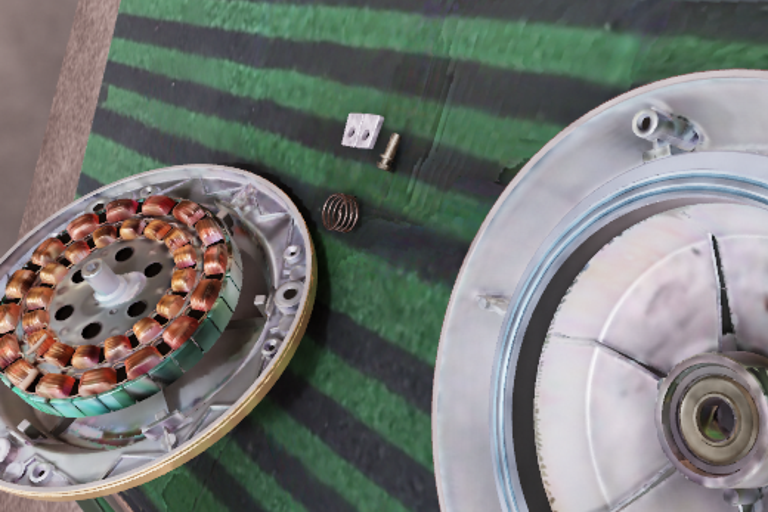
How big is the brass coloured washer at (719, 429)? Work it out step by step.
Actual span ≈ 2.5 cm
Endpoints: (719, 375), (719, 464)
Span in pixels = 464 - 375 = 89 px
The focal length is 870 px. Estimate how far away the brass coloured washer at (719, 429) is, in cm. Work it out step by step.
Distance = focal length · actual span / span in pixels = 870 · 2.5 / 89 = 24.4 cm
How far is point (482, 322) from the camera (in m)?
0.317
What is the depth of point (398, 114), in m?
0.424
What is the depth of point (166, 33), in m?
0.640
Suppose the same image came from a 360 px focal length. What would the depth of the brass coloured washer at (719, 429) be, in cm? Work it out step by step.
Distance = focal length · actual span / span in pixels = 360 · 2.5 / 89 = 10.1 cm
